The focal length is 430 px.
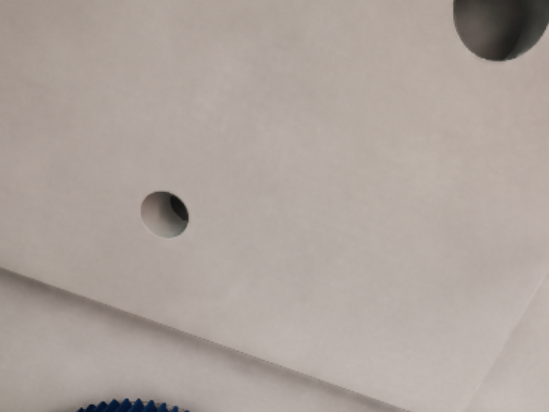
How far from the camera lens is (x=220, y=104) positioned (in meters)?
0.084

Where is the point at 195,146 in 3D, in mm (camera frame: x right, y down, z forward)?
(-13, -10, 86)

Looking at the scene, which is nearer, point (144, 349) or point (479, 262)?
point (479, 262)

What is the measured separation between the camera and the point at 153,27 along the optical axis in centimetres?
8.4

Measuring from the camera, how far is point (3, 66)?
0.090 metres

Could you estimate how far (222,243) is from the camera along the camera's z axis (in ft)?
0.292

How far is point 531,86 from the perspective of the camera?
0.236 feet

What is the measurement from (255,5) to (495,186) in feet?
0.174

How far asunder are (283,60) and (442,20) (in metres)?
0.028

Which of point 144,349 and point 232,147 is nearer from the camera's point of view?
point 232,147

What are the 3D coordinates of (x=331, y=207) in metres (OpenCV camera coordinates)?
(0.012, 0.001, 0.083)

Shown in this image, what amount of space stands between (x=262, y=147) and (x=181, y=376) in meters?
0.066

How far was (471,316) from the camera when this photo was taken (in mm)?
81

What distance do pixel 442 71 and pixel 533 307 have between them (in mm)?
61

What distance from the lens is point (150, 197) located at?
9.2 centimetres

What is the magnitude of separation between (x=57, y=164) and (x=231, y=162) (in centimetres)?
3.2

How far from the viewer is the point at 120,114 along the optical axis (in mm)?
88

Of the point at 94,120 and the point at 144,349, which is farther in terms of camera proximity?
the point at 144,349

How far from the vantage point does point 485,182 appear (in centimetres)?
7.6

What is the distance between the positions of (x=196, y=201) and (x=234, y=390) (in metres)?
0.054

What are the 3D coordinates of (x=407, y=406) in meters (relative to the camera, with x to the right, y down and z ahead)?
(0.030, 0.046, 0.088)
